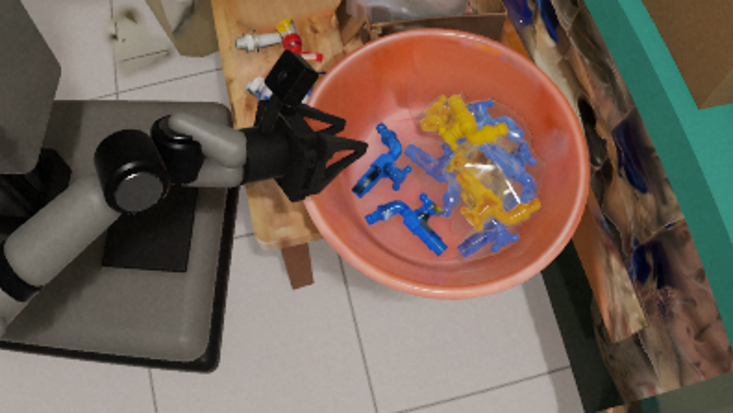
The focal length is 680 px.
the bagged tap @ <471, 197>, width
Just about 10.4 centimeters.
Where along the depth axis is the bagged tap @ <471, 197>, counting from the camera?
The depth is 84.3 centimeters.
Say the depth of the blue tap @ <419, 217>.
Close to 87.8 centimeters.
